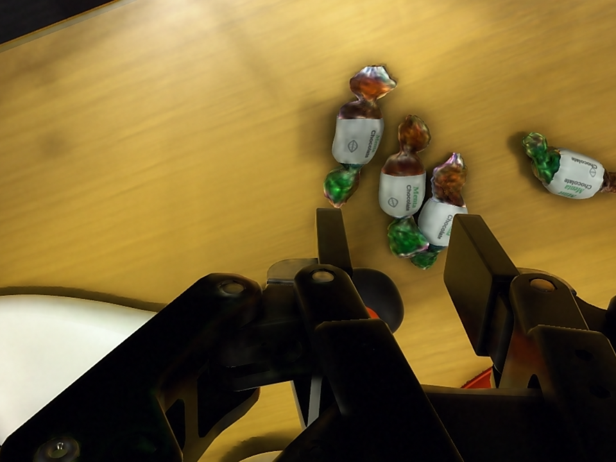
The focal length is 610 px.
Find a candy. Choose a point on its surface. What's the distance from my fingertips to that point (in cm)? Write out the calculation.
Where the fingertips would meet: pixel (393, 241), depth ≈ 17.2 cm
Candy: pixel (360, 120), depth ≈ 26.1 cm
Ahead = object depth - fingertip depth = 26.1 - 17.2 = 8.9 cm
Right of the fingertips ≈ 0.1 cm
Down from the fingertips ≈ -5.0 cm
Distance = √(ahead² + right² + down²) = √(8.9² + 0.1² + (-5.0)²) = 10.2 cm
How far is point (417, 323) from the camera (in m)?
0.324
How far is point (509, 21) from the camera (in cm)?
25.9
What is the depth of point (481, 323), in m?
0.140
